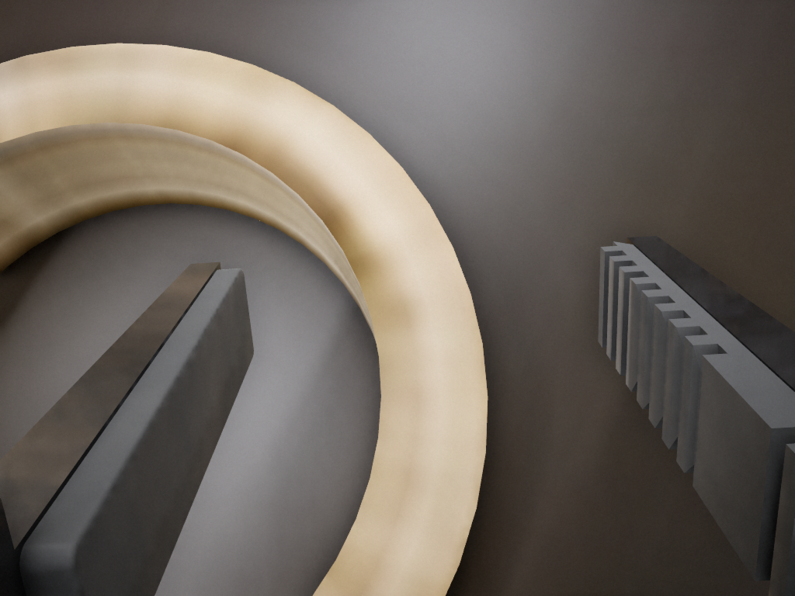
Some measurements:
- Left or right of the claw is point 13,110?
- That's left.
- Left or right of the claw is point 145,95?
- That's left.
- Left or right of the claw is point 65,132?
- That's left.
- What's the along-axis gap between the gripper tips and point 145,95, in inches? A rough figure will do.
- Point 145,95: 1 in.
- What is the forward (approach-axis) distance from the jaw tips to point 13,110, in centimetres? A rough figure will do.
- I'd say 2 cm.
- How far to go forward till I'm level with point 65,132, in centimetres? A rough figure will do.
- Around 2 cm to go.
